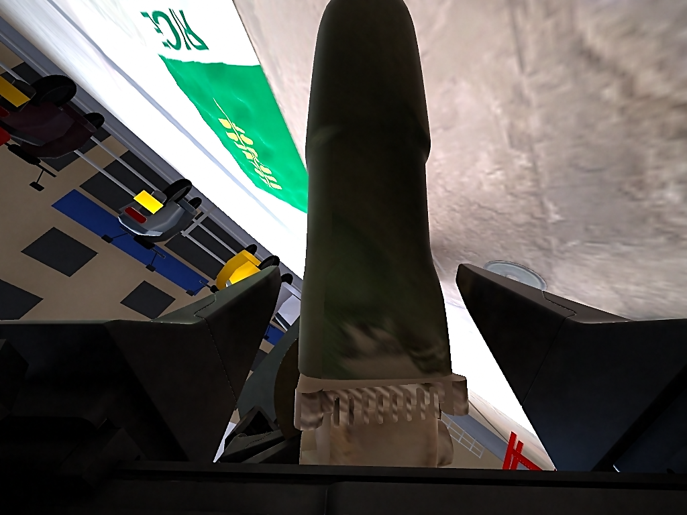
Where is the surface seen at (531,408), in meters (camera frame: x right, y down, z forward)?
(0.059, 0.048, 0.072)

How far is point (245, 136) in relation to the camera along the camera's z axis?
524mm

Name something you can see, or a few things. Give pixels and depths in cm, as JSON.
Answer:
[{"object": "angle grinder", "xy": [370, 127], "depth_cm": 9.4}]

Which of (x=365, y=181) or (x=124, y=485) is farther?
(x=365, y=181)

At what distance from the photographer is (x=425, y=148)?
10.6 centimetres

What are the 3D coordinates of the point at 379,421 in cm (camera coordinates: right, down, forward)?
(1.1, 5.2, 7.3)

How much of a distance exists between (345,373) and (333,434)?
2.1 centimetres

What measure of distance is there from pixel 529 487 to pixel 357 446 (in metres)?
0.06

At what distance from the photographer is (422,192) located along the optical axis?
0.324 feet

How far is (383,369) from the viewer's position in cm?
7.5

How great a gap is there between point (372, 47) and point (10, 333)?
14.4cm

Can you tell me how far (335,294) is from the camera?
3.15 inches

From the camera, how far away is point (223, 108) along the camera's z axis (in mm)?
471

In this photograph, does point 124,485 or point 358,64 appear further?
point 358,64

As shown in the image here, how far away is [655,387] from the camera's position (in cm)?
4.4

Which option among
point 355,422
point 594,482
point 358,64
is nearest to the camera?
point 594,482

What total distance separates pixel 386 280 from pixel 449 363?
0.04 m

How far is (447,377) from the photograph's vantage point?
0.08 meters
